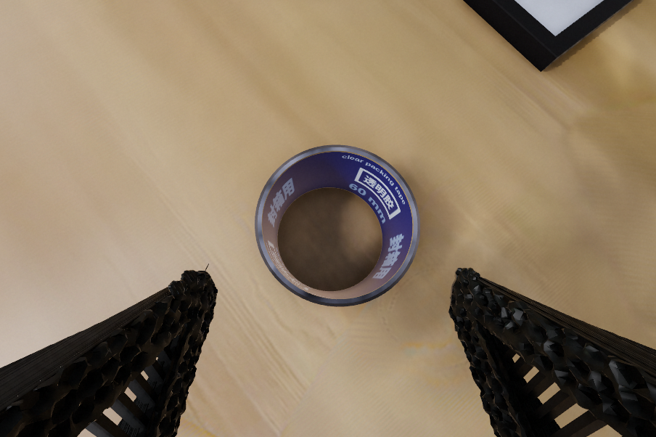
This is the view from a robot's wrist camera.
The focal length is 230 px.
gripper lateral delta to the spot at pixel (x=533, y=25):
right: 0.173 meters
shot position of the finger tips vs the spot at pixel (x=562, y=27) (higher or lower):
lower
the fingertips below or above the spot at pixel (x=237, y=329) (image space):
above
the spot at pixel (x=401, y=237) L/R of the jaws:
right
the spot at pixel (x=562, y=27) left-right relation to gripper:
right
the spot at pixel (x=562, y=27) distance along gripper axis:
0.194 meters
